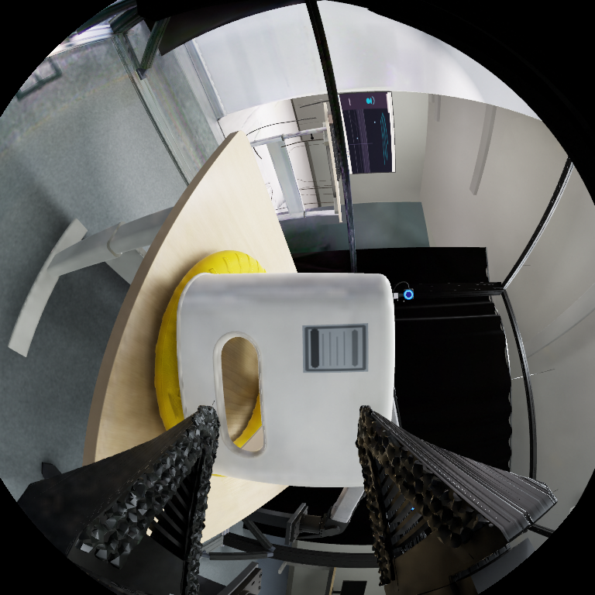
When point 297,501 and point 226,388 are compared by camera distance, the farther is point 297,501.
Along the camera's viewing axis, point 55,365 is 408 mm out.
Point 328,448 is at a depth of 130 mm.
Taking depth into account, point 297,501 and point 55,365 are 1778 mm apart.
